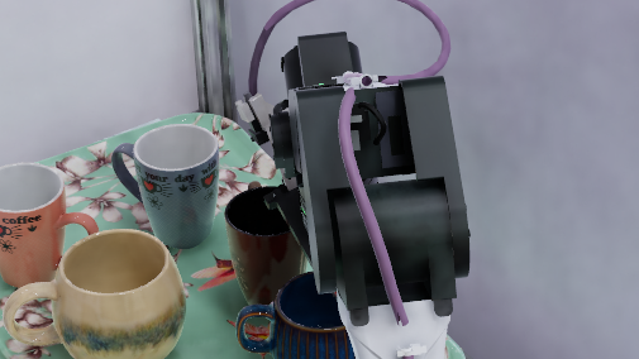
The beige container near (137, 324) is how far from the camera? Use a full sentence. The distance between the lens and the beige container near (137, 324) is 2.01 metres.
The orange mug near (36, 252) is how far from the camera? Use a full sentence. The distance between the lens and the orange mug near (36, 252) is 2.13 metres.
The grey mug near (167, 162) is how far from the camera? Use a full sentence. The distance between the lens and the grey mug near (167, 162) is 2.21 metres.
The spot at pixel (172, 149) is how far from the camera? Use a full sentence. The distance between the lens and the spot at pixel (172, 149) is 2.20 metres.
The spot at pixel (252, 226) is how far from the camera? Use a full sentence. The distance between the lens and the spot at pixel (252, 226) is 2.13 metres.
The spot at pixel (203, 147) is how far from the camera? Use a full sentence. The distance between the lens and the spot at pixel (203, 147) is 2.19 metres.
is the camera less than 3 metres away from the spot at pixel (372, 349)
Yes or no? Yes.
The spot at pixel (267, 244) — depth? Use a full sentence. From the lens, the spot at pixel (267, 244) is about 2.07 metres away.
